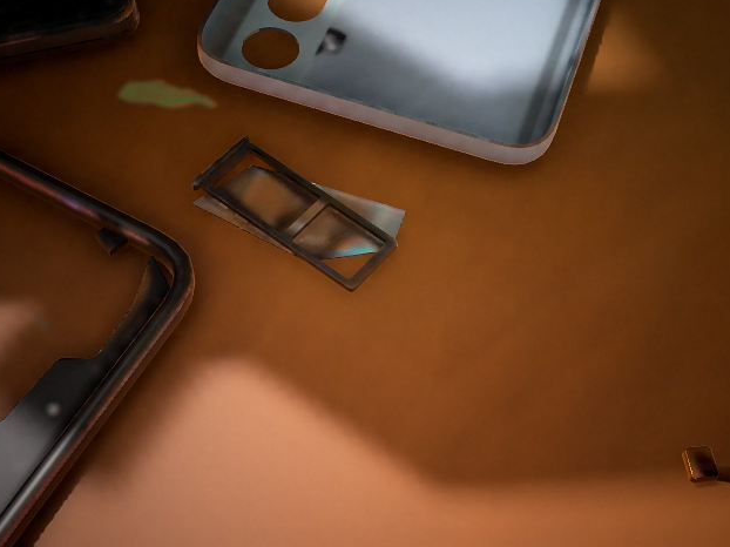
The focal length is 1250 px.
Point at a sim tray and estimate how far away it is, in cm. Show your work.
Position in the image: (279, 208)
Endpoints: (214, 160), (387, 256)
Apparent size = sqrt((387 - 214)^2 + (256 - 160)^2) = 198 px
Real size ≈ 4.1 cm
Depth = focal length * real size / apparent size = 1250 * 4.1 / 198 = 25.9 cm
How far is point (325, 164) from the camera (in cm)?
25.9
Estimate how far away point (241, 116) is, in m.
0.265
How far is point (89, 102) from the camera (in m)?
0.265
